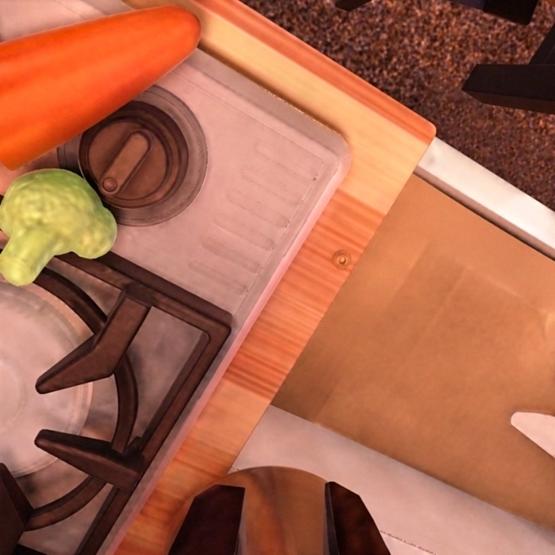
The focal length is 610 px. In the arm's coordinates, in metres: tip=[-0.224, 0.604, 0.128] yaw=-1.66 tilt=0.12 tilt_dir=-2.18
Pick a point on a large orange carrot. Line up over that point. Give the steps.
Large orange carrot: at (44, 83)
Going straight down, the gripper lands at: (258, 379)
Offset right in the image ≈ -0.059 m
Offset up in the image ≈ 0.115 m
Image right, in the arm's axes = (cos(yaw), sin(yaw)) = (cos(-1.66), sin(-1.66)) = (-0.089, -0.996)
Image up, in the arm's axes = (-sin(yaw), cos(yaw)) = (0.996, -0.089)
Move = offset right × image right + offset up × image up = -0.059 × (-0.089, -0.996) + 0.115 × (0.996, -0.089) = (0.120, 0.049) m
Target = tip + move = (-0.224, 0.604) + (0.120, 0.049) = (-0.104, 0.653) m
Length of the move = √(0.120² + 0.049²) = 0.130 m
Lined up before moving (within 0.02 m)? 0.130 ≥ 0.02, so no
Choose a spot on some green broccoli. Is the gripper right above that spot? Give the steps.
Green broccoli: at (85, 227)
Going straight down, the gripper lands at: (258, 379)
Offset right in the image ≈ -0.055 m
Offset up in the image ≈ 0.073 m
Image right, in the arm's axes = (cos(yaw), sin(yaw)) = (cos(-1.66), sin(-1.66)) = (-0.089, -0.996)
Image up, in the arm's axes = (-sin(yaw), cos(yaw)) = (0.996, -0.089)
Move = offset right × image right + offset up × image up = -0.055 × (-0.089, -0.996) + 0.073 × (0.996, -0.089) = (0.078, 0.048) m
Target = tip + move = (-0.224, 0.604) + (0.078, 0.048) = (-0.146, 0.652) m
Length of the move = √(0.078² + 0.048²) = 0.092 m
Lined up (within 0.02 m)? 0.092 ≥ 0.02, so no
